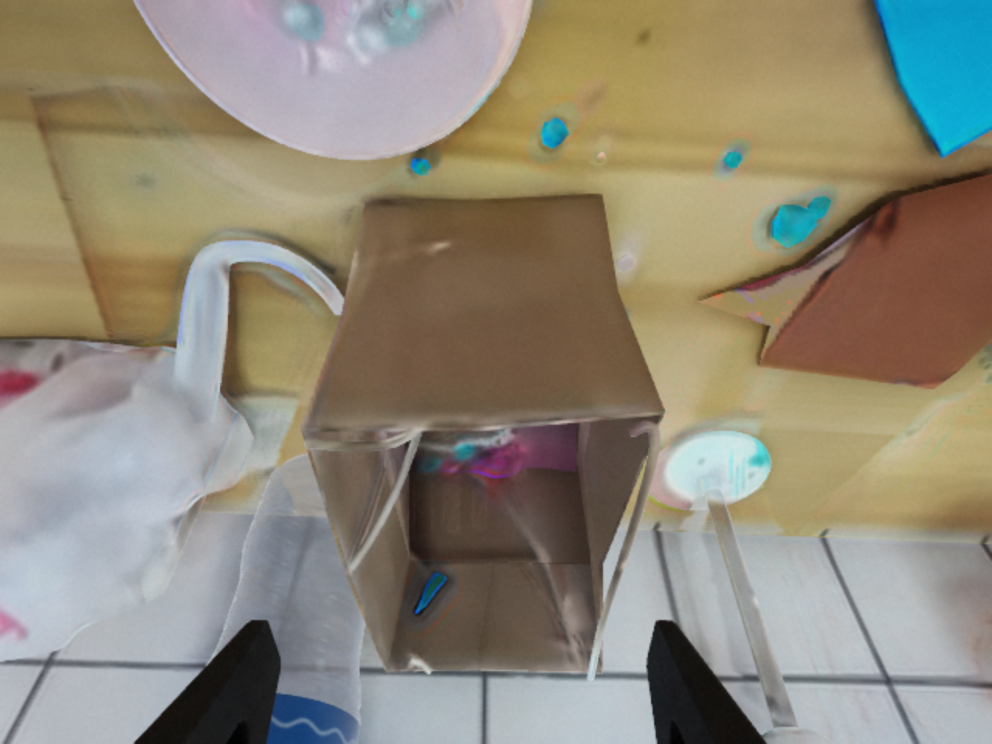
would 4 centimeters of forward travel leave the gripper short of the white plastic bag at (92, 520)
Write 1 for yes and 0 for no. 1
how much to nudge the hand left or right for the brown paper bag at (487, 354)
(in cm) right by 0.4
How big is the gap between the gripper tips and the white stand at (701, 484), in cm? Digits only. 22.2
